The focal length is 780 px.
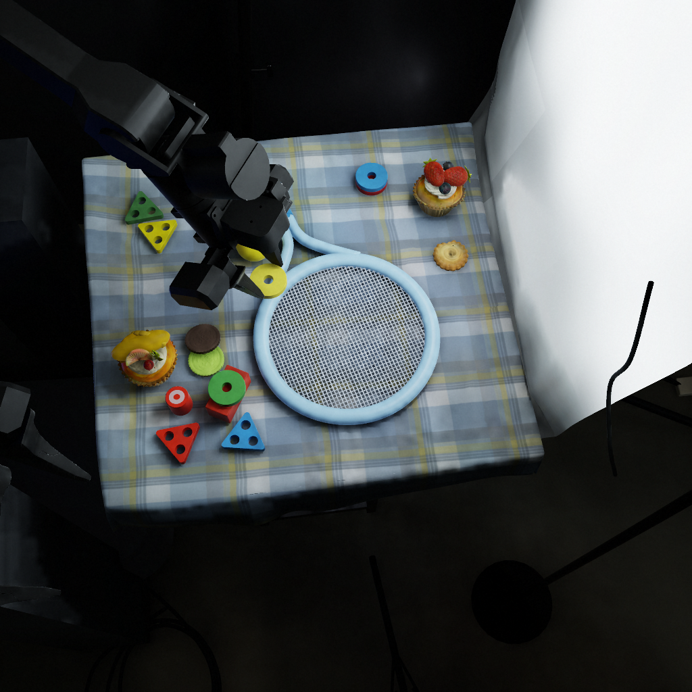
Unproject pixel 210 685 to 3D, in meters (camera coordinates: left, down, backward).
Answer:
(0.262, 0.657, -1.509)

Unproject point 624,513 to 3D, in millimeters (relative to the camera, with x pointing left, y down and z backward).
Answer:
(-585, 354, -1642)

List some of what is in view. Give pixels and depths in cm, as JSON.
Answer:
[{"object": "yellow triangle", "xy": [158, 234], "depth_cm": 103.4}, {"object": "blue racket", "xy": [339, 257], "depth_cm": 100.7}, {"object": "small tan cookie", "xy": [447, 253], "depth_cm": 102.2}, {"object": "red triangle", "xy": [179, 434], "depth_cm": 92.2}, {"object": "strawberry cupcake", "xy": [447, 185], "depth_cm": 100.2}, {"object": "yellow disc", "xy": [278, 274], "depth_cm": 92.0}]

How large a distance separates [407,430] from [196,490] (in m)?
0.256

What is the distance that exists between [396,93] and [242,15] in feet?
1.349

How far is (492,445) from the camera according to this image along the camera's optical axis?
926mm

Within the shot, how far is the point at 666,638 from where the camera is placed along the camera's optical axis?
5.061ft

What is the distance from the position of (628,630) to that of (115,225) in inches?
48.78

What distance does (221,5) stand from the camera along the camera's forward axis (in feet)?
4.330

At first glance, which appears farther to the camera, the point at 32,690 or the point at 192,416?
the point at 32,690

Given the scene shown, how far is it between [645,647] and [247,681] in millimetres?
783

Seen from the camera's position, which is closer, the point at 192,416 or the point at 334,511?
the point at 192,416

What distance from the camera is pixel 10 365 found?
158.4cm

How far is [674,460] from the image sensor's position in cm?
168.9

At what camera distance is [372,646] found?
1537 mm

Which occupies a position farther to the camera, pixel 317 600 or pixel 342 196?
pixel 317 600

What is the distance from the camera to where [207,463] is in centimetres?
91.7

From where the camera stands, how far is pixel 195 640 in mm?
1534
